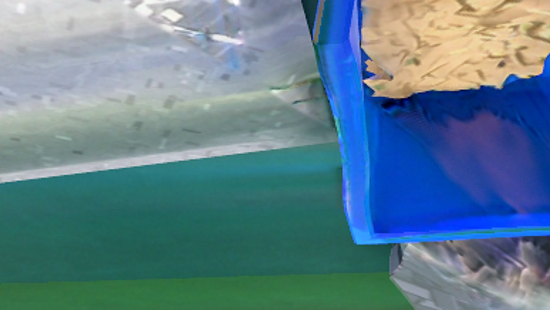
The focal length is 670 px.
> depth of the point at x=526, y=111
About 0.275 m.
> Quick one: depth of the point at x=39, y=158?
About 0.328 m.
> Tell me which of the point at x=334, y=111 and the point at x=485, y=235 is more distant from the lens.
The point at x=485, y=235.
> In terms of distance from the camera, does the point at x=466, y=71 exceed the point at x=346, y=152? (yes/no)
Yes.
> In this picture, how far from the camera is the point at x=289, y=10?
About 0.246 m.
